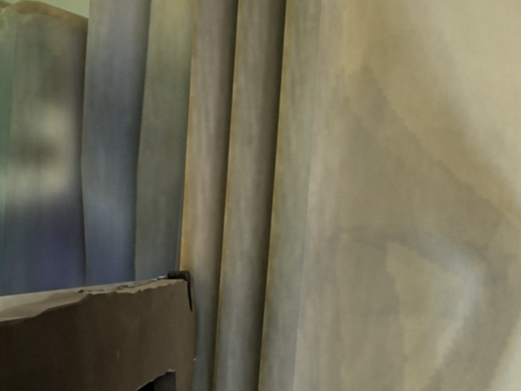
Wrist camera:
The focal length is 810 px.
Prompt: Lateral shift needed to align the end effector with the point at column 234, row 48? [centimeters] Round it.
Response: Left by 2 centimeters

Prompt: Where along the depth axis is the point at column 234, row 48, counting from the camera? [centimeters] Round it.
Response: Approximately 10 centimeters

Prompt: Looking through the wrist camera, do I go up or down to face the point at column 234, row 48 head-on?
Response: Up

